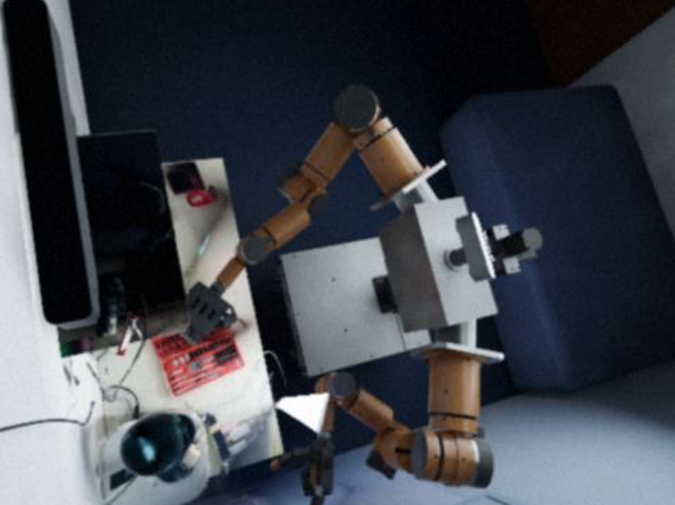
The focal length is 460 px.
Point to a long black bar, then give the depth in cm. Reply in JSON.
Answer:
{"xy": [74, 255], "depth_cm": 96.5}

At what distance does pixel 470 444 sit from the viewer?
1188 mm

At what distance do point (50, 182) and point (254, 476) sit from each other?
168.8 cm

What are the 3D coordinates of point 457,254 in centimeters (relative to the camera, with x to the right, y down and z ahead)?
(31.0, 0.5, 120.5)

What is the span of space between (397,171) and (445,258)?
289 millimetres

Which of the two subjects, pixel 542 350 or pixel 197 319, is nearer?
pixel 197 319

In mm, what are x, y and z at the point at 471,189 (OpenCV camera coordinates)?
(766, -362, 2669)

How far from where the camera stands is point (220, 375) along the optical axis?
1489 mm

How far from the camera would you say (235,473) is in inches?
83.81

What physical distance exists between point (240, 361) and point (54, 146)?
2.776 feet

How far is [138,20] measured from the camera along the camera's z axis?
2511mm

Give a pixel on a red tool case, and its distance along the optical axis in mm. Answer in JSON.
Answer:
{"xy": [165, 361], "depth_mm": 1460}

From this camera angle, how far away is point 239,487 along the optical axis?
6.957ft

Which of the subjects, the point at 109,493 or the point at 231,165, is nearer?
the point at 109,493

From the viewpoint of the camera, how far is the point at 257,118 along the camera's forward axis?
2.585 meters

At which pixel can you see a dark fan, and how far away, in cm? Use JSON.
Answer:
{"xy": [150, 457], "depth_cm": 106.3}

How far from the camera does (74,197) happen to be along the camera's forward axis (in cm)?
99.3

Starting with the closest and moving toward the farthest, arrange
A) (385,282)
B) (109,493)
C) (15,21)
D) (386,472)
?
(15,21), (109,493), (386,472), (385,282)

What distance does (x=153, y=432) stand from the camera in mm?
1082

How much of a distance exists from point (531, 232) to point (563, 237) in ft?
4.715
